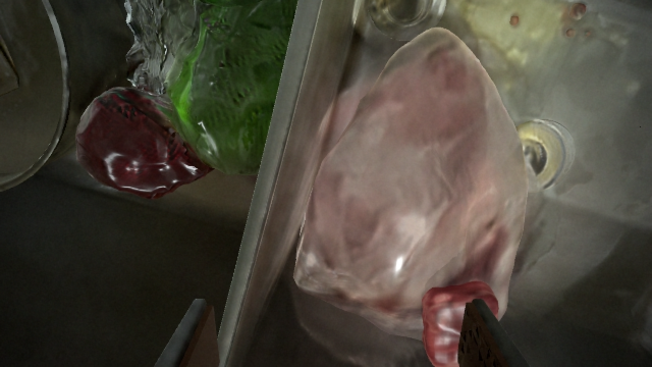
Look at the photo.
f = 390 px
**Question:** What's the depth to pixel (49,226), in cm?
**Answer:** Around 37.9 cm.

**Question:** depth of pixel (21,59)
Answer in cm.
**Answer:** Around 34.4 cm.

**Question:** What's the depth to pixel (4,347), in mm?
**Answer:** Around 260 mm.

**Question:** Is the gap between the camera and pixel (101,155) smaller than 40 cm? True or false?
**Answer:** True.

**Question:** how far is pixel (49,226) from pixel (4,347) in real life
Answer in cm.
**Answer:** Around 14.8 cm.

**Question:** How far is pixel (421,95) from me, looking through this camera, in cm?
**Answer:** Around 30.0 cm.

